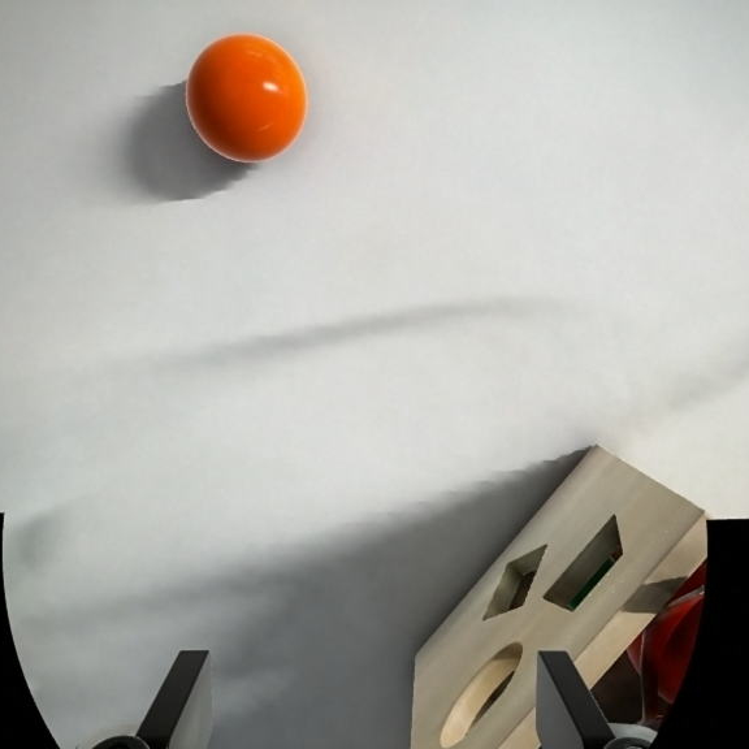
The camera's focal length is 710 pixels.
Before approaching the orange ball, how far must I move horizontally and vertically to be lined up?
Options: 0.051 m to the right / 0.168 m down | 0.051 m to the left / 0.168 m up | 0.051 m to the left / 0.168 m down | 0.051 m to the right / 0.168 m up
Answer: 0.051 m to the left / 0.168 m up
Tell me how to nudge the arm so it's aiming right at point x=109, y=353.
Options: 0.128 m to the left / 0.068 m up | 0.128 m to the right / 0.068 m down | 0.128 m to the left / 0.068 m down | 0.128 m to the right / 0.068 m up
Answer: 0.128 m to the left / 0.068 m up
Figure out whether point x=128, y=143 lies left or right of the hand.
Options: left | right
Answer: left
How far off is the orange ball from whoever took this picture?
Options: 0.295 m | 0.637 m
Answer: 0.295 m
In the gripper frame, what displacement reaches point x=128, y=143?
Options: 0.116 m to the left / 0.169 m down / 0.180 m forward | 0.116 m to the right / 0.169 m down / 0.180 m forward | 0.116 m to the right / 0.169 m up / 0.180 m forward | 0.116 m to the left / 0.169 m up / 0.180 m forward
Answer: 0.116 m to the left / 0.169 m up / 0.180 m forward
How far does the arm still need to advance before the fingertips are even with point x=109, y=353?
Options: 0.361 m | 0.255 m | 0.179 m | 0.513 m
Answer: 0.179 m
